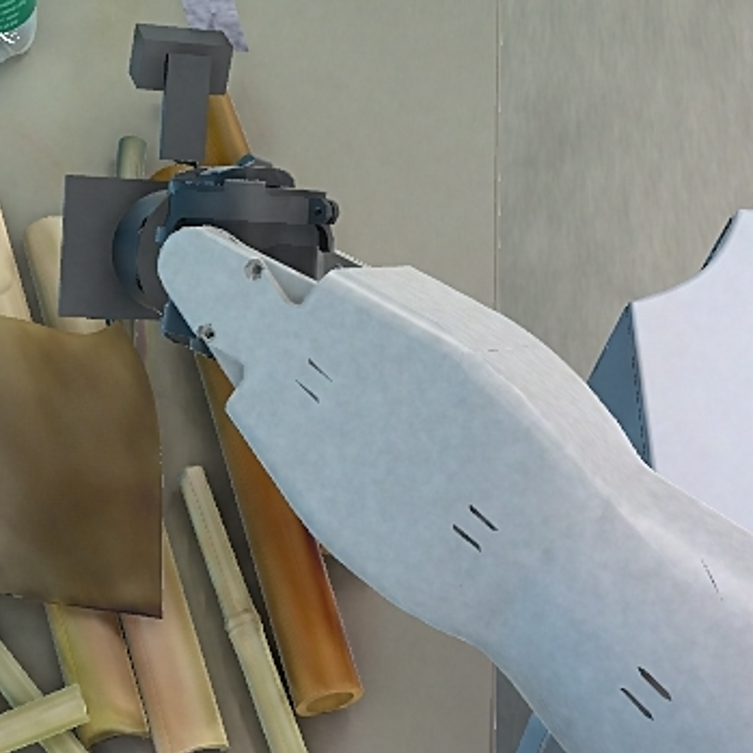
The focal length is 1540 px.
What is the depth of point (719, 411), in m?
1.124
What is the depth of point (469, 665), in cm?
78.1
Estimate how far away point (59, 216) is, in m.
0.910
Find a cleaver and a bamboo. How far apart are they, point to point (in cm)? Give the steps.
Cleaver: pixel (35, 540), depth ≈ 78.8 cm
Bamboo: pixel (85, 654), depth ≈ 75.7 cm
Gap across the image ≈ 5.9 cm
Depth gap = 78.8 - 75.7 = 3.1 cm
Distance = √(gap across the image² + depth gap²) = √(5.9² + 3.1²) = 6.7 cm
